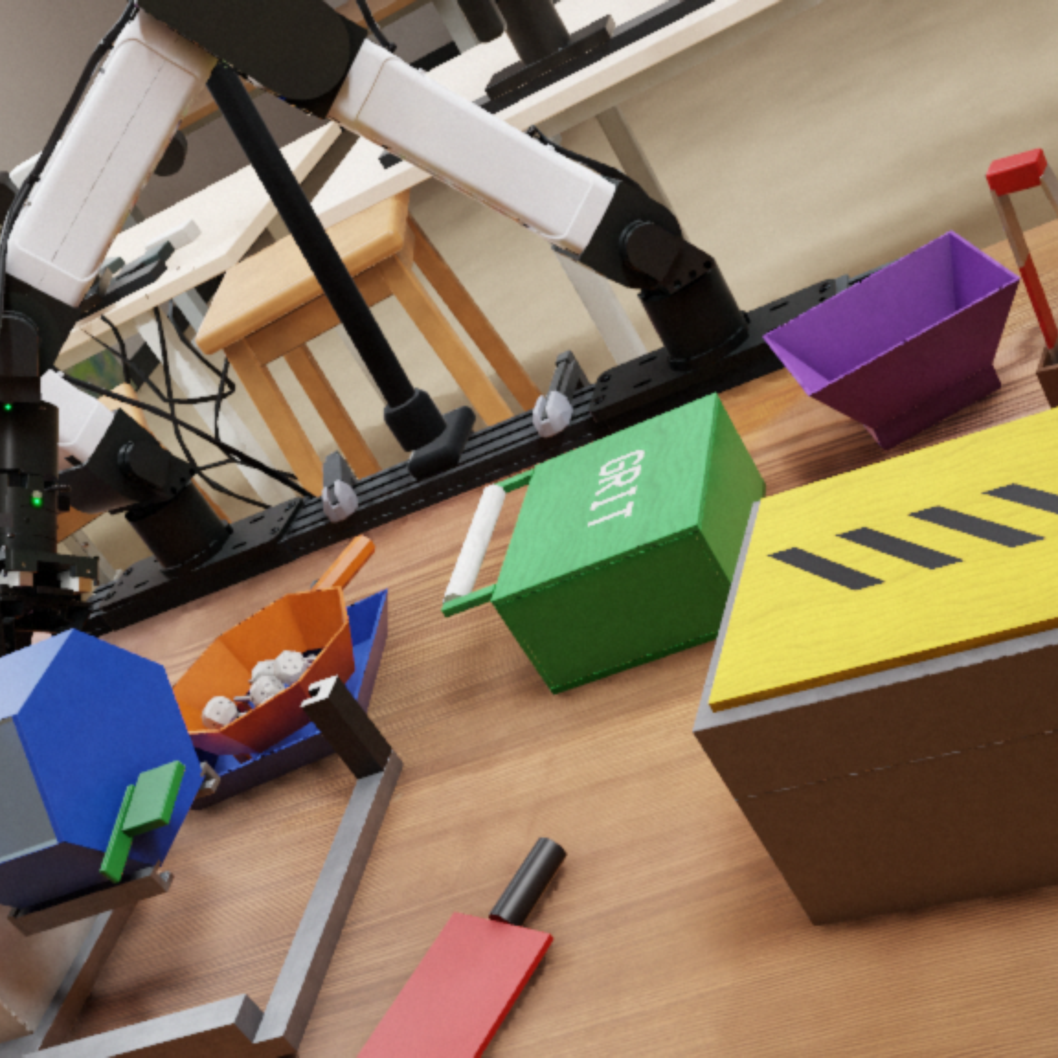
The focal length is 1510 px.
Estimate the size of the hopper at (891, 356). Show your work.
True size ≈ 13.1 cm
Edge pixels: (815, 399), (1017, 286)
Apparent size = √((1017 - 815)² + (399 - 286)²) = 231 px
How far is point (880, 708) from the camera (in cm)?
55.3
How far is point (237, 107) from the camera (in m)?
1.115
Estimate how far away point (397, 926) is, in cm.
77.5
